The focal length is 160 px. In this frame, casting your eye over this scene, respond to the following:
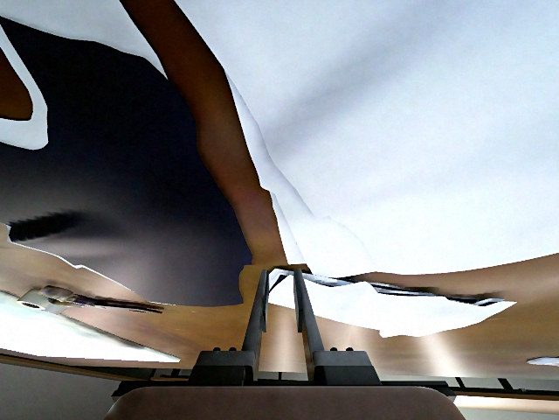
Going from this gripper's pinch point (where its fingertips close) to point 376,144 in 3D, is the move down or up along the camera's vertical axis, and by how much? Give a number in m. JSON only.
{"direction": "up", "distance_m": 0.116}

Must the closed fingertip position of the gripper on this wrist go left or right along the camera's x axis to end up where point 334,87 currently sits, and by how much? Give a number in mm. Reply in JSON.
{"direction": "right", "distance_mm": 36}

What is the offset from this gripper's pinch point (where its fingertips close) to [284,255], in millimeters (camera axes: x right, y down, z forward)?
(6, 9, 115)

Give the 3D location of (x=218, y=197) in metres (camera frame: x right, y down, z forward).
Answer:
(-0.073, -0.015, 0.198)

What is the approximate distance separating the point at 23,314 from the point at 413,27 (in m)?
1.032

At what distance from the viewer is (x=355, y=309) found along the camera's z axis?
0.350 metres

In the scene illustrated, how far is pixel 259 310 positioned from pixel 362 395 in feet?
0.217

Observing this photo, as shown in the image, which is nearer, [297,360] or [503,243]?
[503,243]

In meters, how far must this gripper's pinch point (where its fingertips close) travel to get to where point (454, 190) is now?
0.194

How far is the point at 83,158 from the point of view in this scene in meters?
0.177

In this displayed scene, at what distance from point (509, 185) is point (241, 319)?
0.583 meters

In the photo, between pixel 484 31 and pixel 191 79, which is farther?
pixel 191 79

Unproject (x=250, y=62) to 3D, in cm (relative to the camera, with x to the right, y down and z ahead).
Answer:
(-2.0, -10.1, 11.3)

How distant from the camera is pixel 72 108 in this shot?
14.6 centimetres

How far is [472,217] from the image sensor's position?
18.5 centimetres

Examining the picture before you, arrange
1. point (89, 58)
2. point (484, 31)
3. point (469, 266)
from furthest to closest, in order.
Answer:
point (469, 266) > point (89, 58) > point (484, 31)

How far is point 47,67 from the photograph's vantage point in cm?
12.9

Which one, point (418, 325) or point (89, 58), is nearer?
point (89, 58)

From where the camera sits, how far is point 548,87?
11.2 cm

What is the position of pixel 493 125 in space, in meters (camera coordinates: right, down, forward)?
(0.165, -0.065, 0.127)

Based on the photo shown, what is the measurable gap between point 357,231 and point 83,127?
309 millimetres

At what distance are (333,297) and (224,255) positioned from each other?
8.80 inches

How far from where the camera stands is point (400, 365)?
74.5 centimetres

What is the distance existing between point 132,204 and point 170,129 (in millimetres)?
129

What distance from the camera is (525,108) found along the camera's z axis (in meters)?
0.120

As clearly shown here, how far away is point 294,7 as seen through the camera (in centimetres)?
9.6

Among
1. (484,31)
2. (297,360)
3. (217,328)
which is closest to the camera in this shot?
(484,31)
